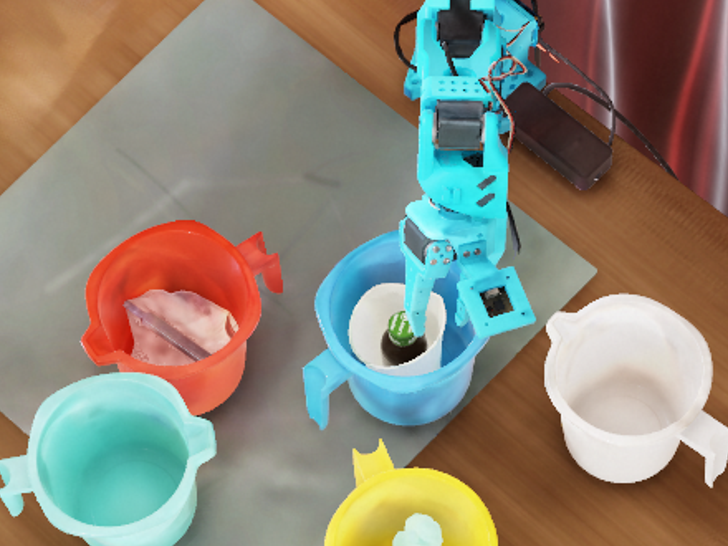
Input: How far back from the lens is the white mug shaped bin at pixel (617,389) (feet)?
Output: 8 ft
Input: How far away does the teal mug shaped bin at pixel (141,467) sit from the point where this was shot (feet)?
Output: 8 ft
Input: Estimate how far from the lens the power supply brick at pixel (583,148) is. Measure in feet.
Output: 8 ft
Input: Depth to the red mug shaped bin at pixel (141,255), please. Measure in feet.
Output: 8 ft
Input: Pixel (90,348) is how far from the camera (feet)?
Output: 8 ft
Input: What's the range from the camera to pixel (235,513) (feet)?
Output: 8 ft
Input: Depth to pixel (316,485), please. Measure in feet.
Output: 8 ft
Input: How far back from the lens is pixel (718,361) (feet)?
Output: 8 ft
